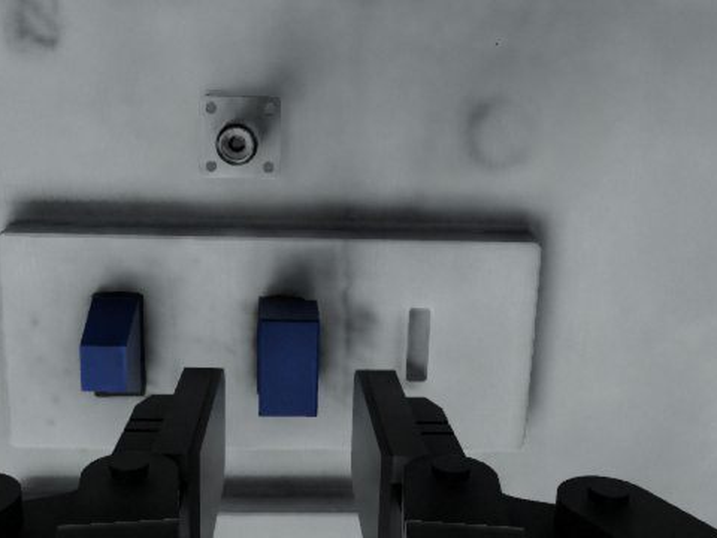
(1) Find the depth of the blue block @ <117, 363>. Use a full sentence.
Solution: In camera coordinates, the blue block @ <117, 363> has a depth of 0.176 metres.
(2) How much distance separates the camera from the spot at <438, 332>? Tell me briefly.
Solution: The depth at the spot at <438, 332> is 0.197 metres.
(3) Could you estimate how far the spot at <407, 287> is from the camera? Use a full sentence.
Solution: Judging by eye, the spot at <407, 287> is 0.194 metres from the camera.
(4) What's the spatial distance between the blue block @ <117, 363> and the spot at <438, 332>? Use a full sentence.
Solution: The segment joining the blue block @ <117, 363> and the spot at <438, 332> has a length of 0.069 metres.
(5) In this photo, does the spot at <169, 97> lie less than 0.38 metres from the point the shot was taken from?
Solution: yes
